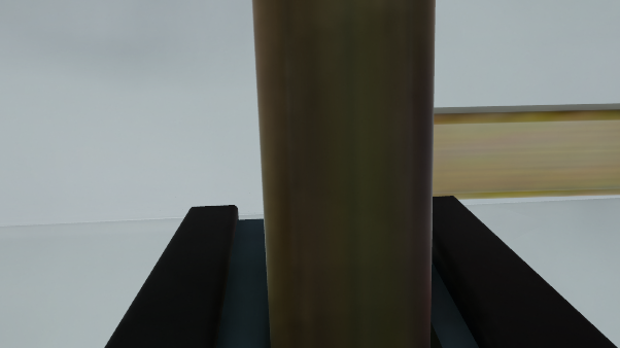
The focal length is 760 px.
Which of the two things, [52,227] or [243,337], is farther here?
[52,227]

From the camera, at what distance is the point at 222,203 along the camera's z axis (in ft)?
1.594

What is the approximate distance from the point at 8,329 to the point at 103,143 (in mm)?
150

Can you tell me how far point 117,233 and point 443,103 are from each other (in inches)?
9.37

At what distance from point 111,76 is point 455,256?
329mm

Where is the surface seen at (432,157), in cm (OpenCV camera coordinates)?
(0.6, -0.1, 3.9)

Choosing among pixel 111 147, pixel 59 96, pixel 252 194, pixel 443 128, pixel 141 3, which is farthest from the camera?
pixel 252 194

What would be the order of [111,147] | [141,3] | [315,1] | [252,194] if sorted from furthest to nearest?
[252,194] > [111,147] > [141,3] > [315,1]

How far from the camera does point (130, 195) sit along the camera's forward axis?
1.537ft

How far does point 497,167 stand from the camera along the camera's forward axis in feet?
0.568

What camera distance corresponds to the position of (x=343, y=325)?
0.040 meters

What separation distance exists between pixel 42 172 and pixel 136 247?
8.9 centimetres

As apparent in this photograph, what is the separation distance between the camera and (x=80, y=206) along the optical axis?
0.479 meters

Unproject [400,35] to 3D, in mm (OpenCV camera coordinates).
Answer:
(4, -7, 36)

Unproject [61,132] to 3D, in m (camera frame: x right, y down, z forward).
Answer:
(-0.131, -0.022, 0.401)

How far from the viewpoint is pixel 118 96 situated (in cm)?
37.5

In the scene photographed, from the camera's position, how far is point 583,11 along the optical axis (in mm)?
337

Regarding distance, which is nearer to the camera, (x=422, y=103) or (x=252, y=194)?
(x=422, y=103)

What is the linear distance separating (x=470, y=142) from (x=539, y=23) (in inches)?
7.63

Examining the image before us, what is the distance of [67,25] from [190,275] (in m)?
0.300

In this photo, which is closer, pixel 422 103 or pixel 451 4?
pixel 422 103

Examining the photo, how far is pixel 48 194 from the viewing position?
18.17 inches

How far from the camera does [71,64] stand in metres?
0.350
